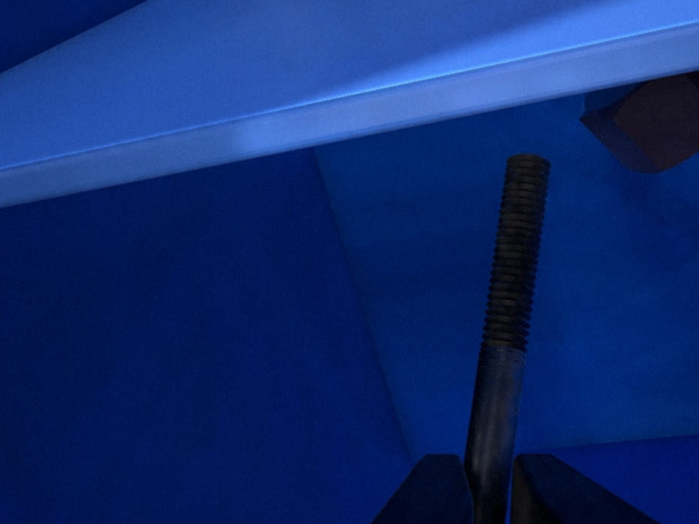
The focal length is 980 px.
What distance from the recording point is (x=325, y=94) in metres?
0.050

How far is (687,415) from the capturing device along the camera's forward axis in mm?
181

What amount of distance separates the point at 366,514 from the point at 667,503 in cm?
5.2

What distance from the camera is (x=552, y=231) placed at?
6.73 inches

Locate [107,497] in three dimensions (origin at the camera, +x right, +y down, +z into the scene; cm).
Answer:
(-2.5, 2.4, 10.3)

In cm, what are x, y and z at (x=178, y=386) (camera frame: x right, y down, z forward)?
(-2.1, 1.5, 11.9)

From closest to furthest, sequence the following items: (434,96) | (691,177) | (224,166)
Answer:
(434,96) < (224,166) < (691,177)

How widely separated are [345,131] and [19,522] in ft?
0.190

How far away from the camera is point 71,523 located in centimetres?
9.7

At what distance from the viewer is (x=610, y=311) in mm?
175

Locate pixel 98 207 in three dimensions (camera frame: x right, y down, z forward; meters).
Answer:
(-0.028, -0.006, 0.109)

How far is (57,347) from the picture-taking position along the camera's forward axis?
0.324 ft

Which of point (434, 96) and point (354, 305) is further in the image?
point (354, 305)

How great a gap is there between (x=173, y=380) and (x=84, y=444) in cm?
1.9

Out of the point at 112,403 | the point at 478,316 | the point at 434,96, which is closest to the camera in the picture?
the point at 434,96

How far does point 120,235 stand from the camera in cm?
11.2

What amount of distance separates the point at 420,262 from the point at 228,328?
0.182 ft

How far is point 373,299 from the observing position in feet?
0.609

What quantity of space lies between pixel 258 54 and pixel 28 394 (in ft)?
0.146

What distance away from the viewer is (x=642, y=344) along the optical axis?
0.579 ft

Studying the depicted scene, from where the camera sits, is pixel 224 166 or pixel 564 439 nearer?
pixel 224 166

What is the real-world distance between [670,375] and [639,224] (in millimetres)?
31

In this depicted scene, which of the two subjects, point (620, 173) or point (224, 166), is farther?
point (620, 173)
